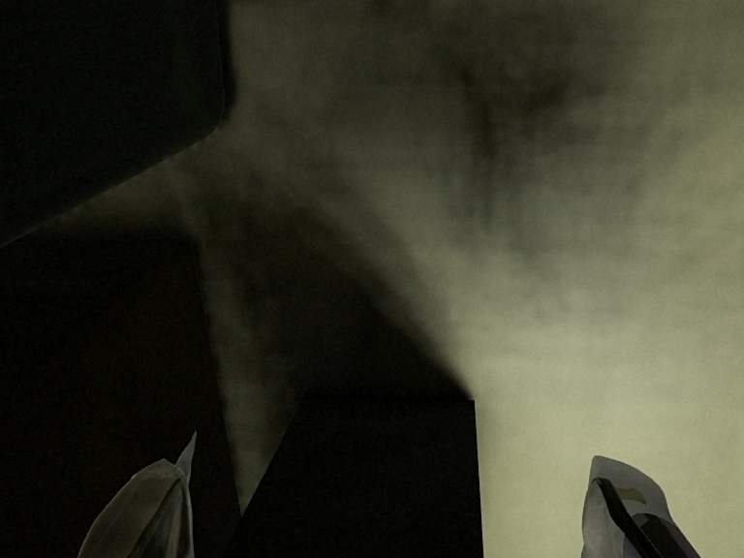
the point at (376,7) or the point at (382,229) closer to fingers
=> point at (382,229)
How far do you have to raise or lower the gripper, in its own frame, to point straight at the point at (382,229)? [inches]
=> up by 1.6
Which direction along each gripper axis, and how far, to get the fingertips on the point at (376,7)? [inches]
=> left by 0.1; up by 3.5; forward by 1.6
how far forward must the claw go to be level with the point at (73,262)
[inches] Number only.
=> 1.4
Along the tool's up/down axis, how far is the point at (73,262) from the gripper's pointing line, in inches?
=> up by 1.3
